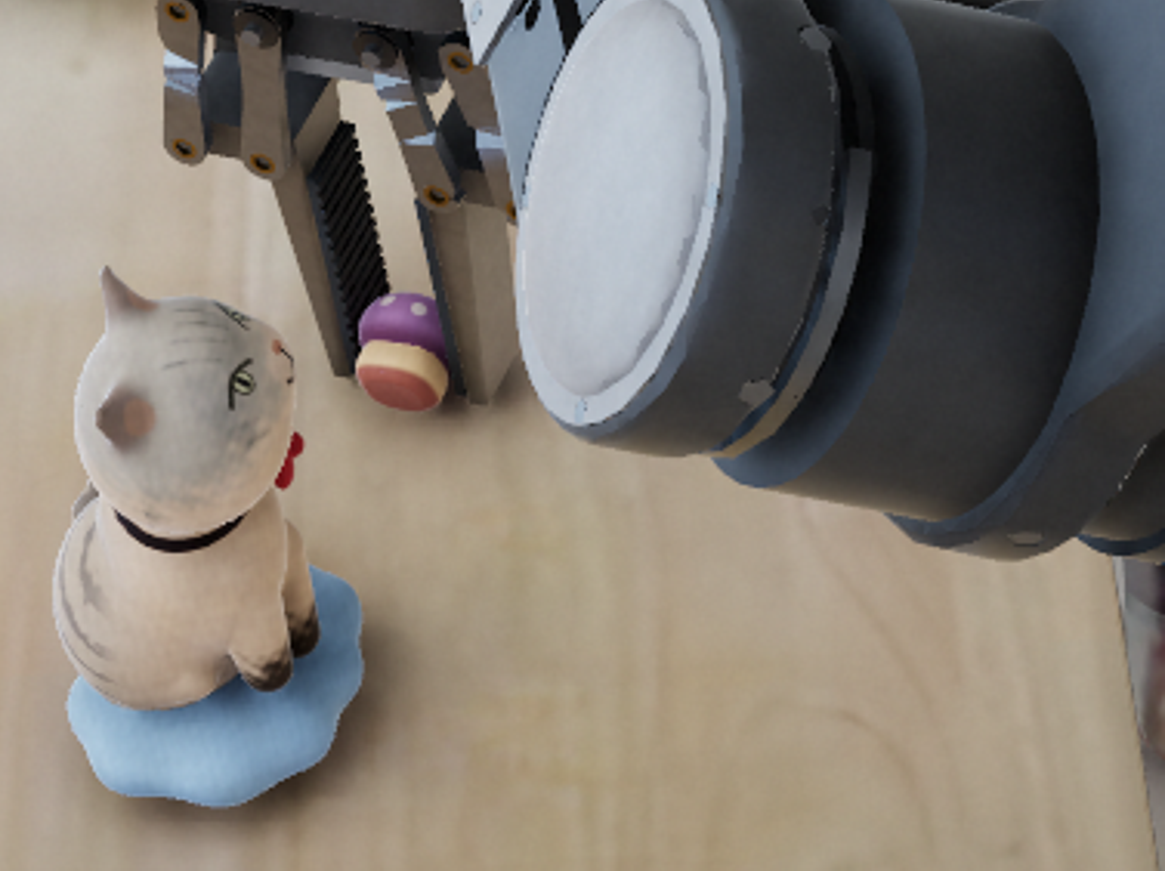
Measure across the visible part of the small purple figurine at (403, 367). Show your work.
Actual size: about 2.7 cm
Edge pixels: (403, 294), (403, 410)
Size in pixels = 410 - 294 = 116 px
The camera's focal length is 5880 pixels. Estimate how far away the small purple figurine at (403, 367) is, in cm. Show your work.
Distance from the camera = focal length * actual size / size in pixels = 5880 * 2.7 / 116 = 136.9 cm
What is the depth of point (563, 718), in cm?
124.9
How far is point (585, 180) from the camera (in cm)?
87.8
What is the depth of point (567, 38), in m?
0.907
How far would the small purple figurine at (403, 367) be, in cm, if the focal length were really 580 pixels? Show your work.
Distance from the camera = focal length * actual size / size in pixels = 580 * 2.7 / 116 = 13.5 cm
